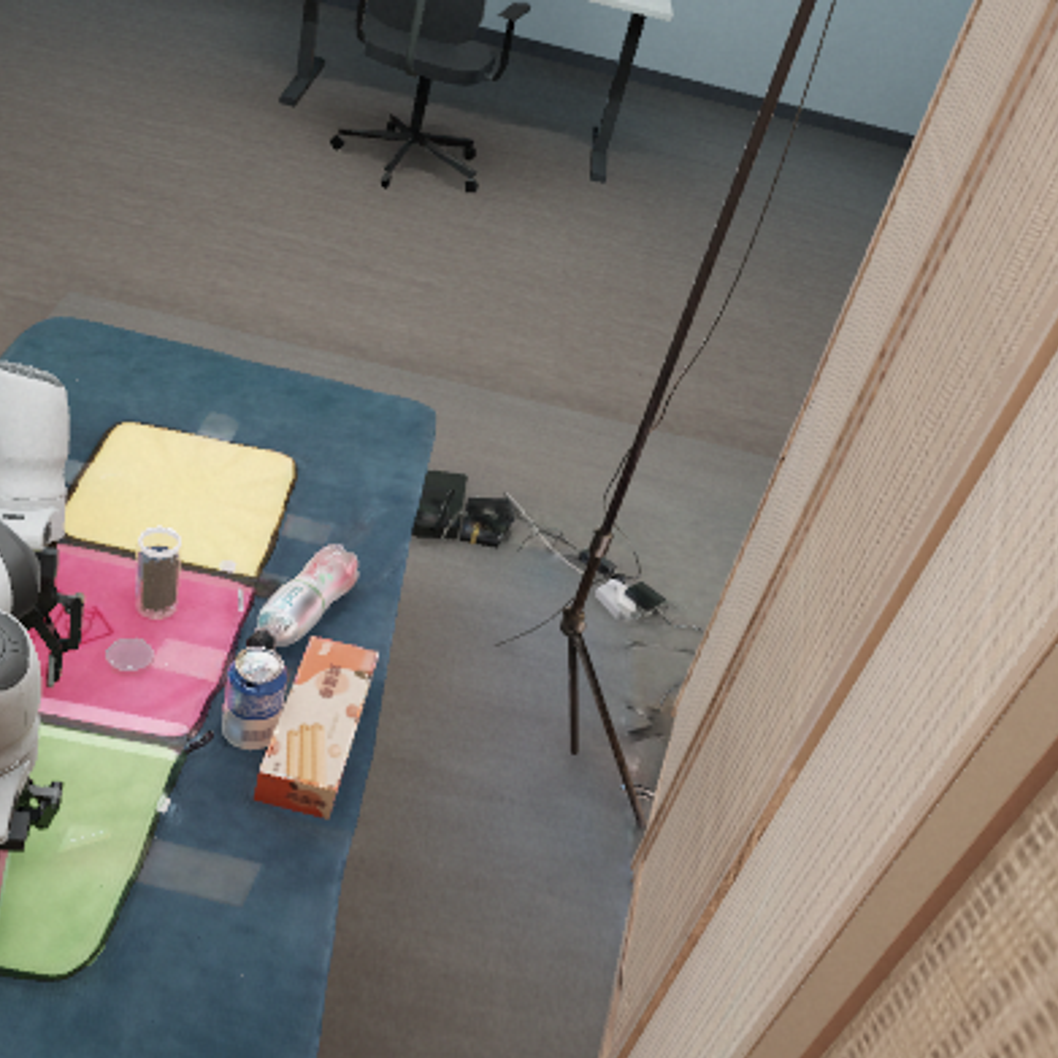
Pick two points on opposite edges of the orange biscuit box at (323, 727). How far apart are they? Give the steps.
True size ≈ 8.5 cm
Endpoints: (281, 715), (354, 737)
Size in the image = √((354 - 281)² + (737 - 715)²) = 76 px
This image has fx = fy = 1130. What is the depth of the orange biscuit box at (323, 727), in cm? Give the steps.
Distance = focal length × true size / size in the image = 1130 × 8.5 / 76 = 126.4 cm
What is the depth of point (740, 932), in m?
1.153
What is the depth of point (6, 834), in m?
0.936
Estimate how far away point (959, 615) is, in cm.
83.4
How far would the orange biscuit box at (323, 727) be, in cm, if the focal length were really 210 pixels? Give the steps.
Distance = focal length × true size / size in the image = 210 × 8.5 / 76 = 23.5 cm
